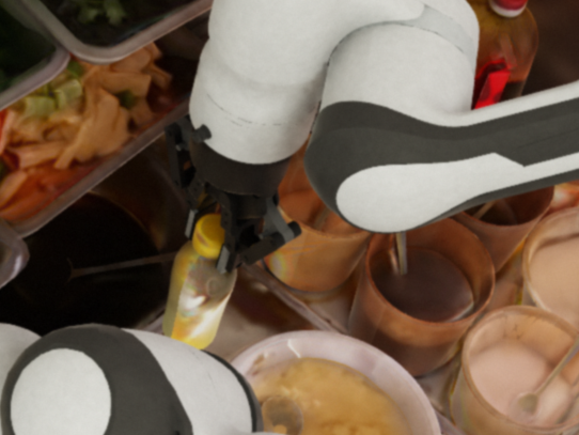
**How far is the surface at (x=135, y=223) located from the spoon at (x=520, y=404), in feet? Digits only.**
1.4

**Find the distance between the surface at (x=146, y=5) and the camera. Give it in feet. Digits only.**
4.4

**What is the distance between the camera and the spoon at (x=520, y=404), in feet? Digits only.**
5.6

**Distance to the surface at (x=135, y=223) exceeds distance to the surface at (x=415, y=20) by how much, in feet? Digits only.**
2.1

**How far away from the viewer does the surface at (x=358, y=164) sit, in feet? Digits only.**
3.5

